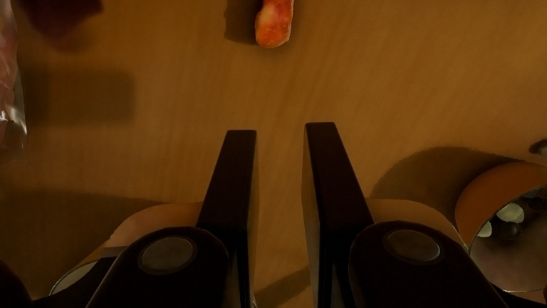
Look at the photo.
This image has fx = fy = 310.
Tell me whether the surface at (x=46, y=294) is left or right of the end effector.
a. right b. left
b
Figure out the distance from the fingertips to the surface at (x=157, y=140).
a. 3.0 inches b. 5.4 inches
a
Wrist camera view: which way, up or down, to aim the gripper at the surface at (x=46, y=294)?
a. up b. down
b
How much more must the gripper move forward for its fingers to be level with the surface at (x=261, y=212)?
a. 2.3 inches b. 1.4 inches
a
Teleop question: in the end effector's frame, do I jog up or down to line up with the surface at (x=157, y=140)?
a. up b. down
b
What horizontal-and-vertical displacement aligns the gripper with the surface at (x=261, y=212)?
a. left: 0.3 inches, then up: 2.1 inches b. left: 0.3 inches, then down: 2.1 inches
b
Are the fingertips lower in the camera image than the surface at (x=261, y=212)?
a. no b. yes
a
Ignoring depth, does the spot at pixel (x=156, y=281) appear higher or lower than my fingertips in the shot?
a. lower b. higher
a
